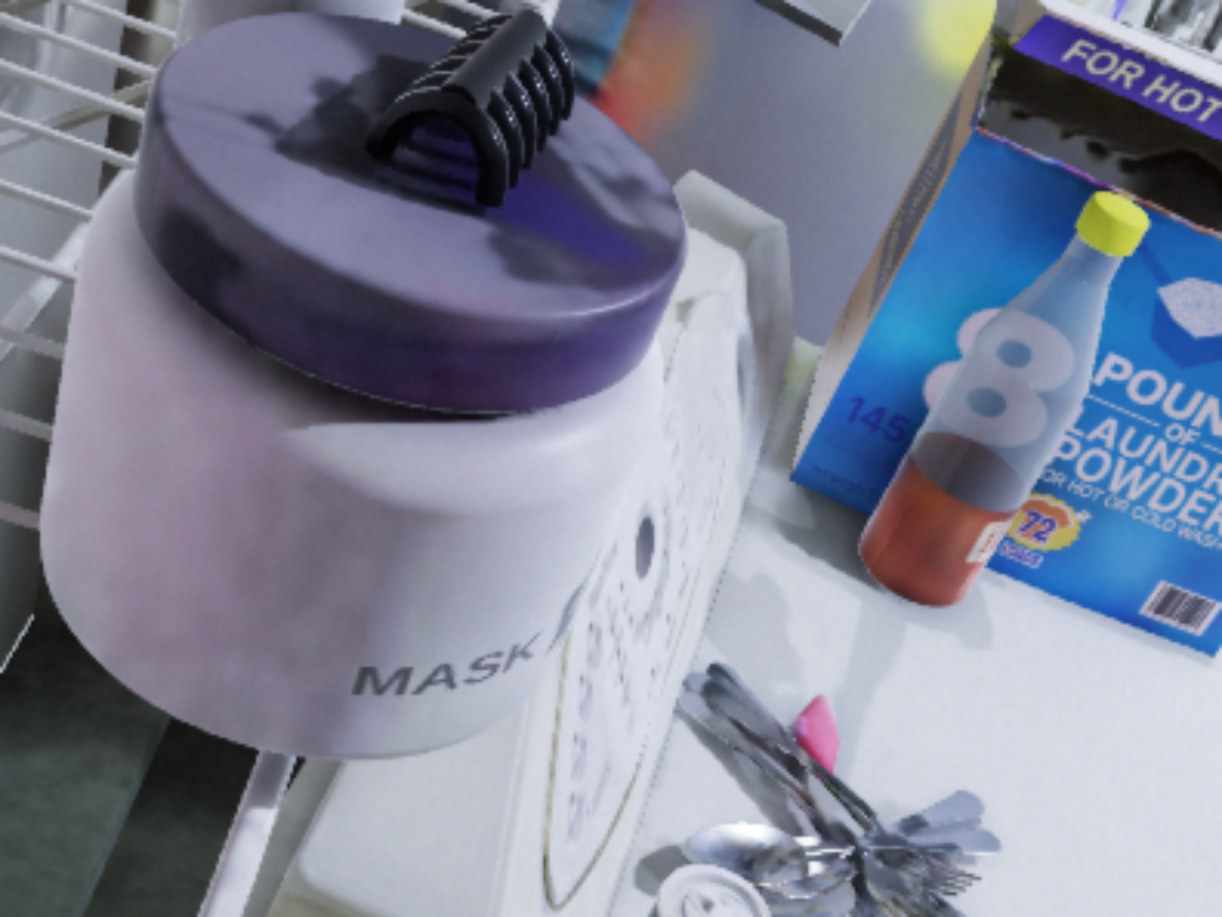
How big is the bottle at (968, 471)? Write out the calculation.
Physical span: about 21.9 cm
Opposite edges: (897, 595), (1096, 250)
Apparent span = sqrt((1096 - 897)^2 + (595 - 250)^2) = 398 px
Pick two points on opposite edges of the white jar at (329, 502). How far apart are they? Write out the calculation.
Physical span: about 8.9 cm
Opposite edges: (55, 416), (588, 583)
Apparent span = sqrt((588 - 55)^2 + (583 - 416)^2) = 559 px
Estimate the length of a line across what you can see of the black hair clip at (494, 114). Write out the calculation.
Physical span: about 2.1 cm
Opposite edges: (432, 66), (540, 151)
Apparent span = sqrt((540 - 432)^2 + (151 - 66)^2) = 137 px
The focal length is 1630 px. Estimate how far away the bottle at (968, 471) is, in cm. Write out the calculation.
Depth = focal length * physical span / apparent span = 1630 * 21.9 / 398 = 89.7 cm
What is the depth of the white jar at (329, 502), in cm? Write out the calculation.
Depth = focal length * physical span / apparent span = 1630 * 8.9 / 559 = 26.0 cm
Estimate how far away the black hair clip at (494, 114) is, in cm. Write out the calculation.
Depth = focal length * physical span / apparent span = 1630 * 2.1 / 137 = 25.0 cm
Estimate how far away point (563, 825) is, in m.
0.606
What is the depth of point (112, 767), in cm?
175.9
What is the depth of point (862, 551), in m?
0.935
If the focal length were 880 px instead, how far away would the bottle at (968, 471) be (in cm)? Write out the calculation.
Depth = focal length * physical span / apparent span = 880 * 21.9 / 398 = 48.4 cm
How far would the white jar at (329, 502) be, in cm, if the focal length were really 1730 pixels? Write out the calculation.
Depth = focal length * physical span / apparent span = 1730 * 8.9 / 559 = 27.5 cm
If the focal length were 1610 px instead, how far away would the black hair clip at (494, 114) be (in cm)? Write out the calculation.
Depth = focal length * physical span / apparent span = 1610 * 2.1 / 137 = 24.7 cm
